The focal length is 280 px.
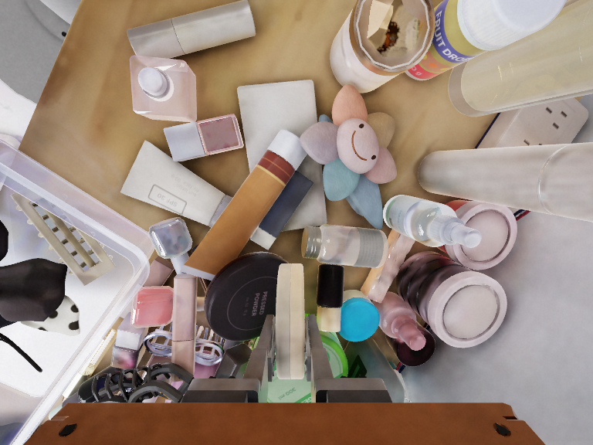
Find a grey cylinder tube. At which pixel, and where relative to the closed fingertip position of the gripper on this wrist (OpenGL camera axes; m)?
[178, 39], offset (-0.090, 0.213, -0.040)

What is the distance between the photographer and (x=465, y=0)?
0.575ft

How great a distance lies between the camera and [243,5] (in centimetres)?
21.9

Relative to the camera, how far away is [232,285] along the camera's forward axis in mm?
237

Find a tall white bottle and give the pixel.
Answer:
(480, 166)

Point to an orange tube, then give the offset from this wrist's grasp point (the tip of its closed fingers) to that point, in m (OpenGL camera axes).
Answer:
(267,187), offset (-0.021, 0.097, -0.053)

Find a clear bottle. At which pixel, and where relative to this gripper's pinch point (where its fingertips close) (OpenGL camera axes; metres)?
(351,244), offset (0.056, 0.046, -0.082)

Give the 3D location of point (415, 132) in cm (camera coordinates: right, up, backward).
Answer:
(12.3, 9.3, -28.5)

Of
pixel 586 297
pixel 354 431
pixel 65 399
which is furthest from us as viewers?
pixel 65 399

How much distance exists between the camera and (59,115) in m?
0.24

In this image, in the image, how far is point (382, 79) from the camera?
0.728 feet

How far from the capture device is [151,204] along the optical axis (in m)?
0.26

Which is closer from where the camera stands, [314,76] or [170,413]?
[170,413]

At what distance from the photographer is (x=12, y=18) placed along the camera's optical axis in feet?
1.71

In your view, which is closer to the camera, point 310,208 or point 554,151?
point 554,151

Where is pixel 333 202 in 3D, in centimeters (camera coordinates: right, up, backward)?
(3.9, 2.1, -28.9)

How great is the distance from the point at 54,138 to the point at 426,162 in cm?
34.8

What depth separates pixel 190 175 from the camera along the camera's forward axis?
250 millimetres

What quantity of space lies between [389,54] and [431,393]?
324 mm

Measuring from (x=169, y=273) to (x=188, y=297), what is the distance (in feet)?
0.13

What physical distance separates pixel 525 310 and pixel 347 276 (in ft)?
0.53
